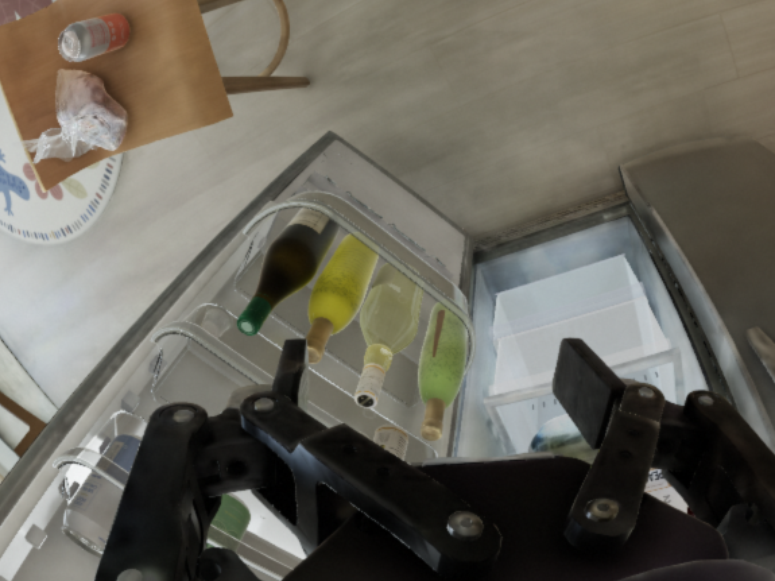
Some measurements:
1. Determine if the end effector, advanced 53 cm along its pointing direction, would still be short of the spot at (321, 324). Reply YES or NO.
NO
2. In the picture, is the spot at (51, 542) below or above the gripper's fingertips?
below
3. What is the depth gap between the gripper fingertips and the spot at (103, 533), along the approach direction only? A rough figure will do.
12 cm
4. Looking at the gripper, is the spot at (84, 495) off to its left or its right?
left
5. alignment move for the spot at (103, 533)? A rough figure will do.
left 25 cm; down 24 cm
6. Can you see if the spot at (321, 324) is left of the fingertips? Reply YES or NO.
YES
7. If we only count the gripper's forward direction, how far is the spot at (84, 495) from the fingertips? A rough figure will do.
14 cm
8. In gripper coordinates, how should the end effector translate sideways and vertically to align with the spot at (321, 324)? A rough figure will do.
left 6 cm; down 16 cm
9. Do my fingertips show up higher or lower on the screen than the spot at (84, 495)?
higher
